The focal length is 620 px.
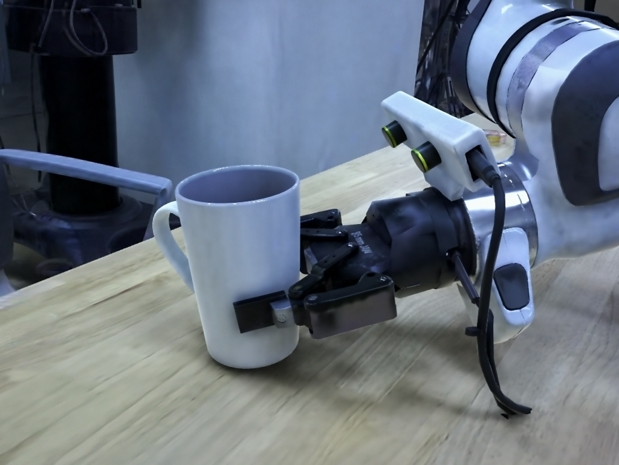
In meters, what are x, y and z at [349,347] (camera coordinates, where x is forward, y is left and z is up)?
(0.476, -0.031, -0.088)

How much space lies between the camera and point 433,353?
0.47 meters

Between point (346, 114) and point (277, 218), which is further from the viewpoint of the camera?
point (346, 114)

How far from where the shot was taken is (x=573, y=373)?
46.0 centimetres

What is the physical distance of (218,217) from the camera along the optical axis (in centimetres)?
38.3

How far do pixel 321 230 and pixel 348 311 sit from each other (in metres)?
0.10

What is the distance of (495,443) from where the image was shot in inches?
15.06

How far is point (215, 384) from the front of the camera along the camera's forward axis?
1.385 feet

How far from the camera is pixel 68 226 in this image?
1782mm

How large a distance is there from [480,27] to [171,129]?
184.8 cm

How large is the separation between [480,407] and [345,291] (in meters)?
0.12

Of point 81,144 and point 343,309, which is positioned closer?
point 343,309

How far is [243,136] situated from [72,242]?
2.124ft

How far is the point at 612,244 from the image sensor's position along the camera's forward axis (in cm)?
46.4

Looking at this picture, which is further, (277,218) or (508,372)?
(508,372)

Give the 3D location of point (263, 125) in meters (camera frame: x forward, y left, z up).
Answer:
(1.972, 0.146, 0.343)

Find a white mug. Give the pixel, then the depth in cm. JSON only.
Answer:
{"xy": [228, 252], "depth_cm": 39.3}

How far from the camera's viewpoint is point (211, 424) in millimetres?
384
